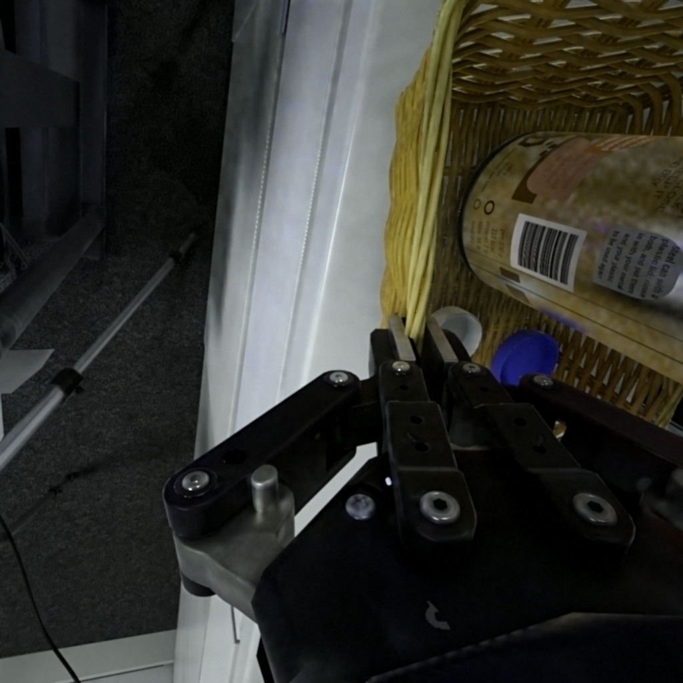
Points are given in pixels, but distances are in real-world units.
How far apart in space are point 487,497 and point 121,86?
108.5 cm

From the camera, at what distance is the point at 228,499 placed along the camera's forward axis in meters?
0.08

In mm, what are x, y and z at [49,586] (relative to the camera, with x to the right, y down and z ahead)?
(-888, 746, 1346)

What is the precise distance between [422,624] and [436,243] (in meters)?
0.17

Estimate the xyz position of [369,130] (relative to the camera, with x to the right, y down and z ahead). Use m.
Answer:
(0.013, -0.101, 0.211)

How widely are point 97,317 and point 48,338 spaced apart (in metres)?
0.12

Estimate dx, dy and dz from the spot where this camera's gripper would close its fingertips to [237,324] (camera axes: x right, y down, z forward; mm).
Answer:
(-152, -20, 365)

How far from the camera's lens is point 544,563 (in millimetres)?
73

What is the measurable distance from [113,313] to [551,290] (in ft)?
3.64

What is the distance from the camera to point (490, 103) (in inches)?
7.37

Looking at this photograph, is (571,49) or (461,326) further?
(461,326)

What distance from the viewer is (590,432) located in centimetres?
10.8

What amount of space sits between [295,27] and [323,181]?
0.585ft

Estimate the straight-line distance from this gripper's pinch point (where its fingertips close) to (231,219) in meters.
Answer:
0.55

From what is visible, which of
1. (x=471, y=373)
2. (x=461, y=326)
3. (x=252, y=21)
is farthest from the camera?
(x=252, y=21)

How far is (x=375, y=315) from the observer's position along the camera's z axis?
255 mm

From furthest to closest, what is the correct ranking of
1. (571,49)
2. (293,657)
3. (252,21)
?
(252,21) → (571,49) → (293,657)

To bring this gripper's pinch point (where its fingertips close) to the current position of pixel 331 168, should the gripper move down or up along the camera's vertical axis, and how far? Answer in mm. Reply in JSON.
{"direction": "up", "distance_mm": 90}

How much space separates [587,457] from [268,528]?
3.00 inches

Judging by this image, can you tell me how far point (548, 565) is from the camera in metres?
0.07

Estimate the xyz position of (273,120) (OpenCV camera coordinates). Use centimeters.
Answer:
(-6.4, -21.0, 41.9)

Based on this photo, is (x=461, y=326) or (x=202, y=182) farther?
(x=202, y=182)

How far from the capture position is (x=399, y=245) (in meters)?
0.15

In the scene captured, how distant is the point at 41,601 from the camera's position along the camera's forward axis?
1358 millimetres

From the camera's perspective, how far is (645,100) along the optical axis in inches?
7.94

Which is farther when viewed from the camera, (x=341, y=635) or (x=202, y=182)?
(x=202, y=182)

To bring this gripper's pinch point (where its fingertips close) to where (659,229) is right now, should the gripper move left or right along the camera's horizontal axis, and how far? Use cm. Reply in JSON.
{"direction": "right", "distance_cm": 6.1}
